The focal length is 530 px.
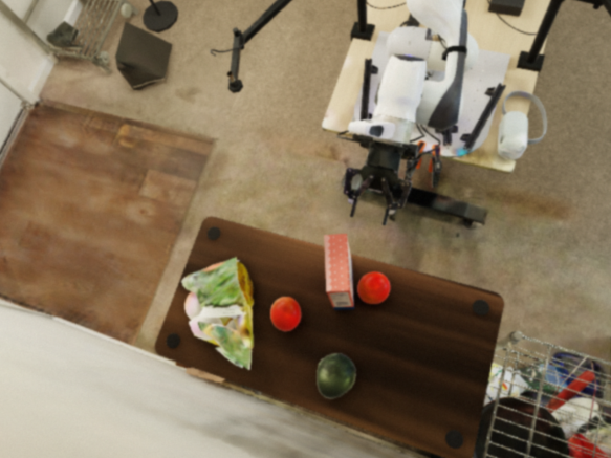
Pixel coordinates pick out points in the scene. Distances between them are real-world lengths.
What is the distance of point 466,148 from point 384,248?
782mm

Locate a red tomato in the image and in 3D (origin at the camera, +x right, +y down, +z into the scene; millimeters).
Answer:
(375, 292), at (124, 113, 955)

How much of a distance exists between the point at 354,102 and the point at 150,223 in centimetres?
132.0

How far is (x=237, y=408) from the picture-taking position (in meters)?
1.644

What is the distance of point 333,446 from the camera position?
1.539 meters

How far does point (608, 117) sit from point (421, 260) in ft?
3.553

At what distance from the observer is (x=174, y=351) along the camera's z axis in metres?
1.017

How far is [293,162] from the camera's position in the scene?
267.5cm

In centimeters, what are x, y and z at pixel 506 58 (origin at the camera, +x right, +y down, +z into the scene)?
(70.9, -60.5, 191.3)

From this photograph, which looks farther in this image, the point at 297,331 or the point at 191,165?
the point at 191,165

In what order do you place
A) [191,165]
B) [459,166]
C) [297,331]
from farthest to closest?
[191,165] > [459,166] > [297,331]

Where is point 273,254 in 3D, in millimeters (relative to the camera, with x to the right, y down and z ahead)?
(-65, 50, 1056)

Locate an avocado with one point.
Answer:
(333, 376)

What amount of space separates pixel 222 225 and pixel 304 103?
180.9 cm

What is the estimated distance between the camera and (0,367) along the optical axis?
94.5 cm

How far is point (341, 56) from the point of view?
2.822m

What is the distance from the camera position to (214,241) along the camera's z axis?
108.1cm

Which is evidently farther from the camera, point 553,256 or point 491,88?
point 553,256

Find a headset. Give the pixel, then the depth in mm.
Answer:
(509, 126), 1764 mm

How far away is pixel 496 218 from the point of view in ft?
8.029
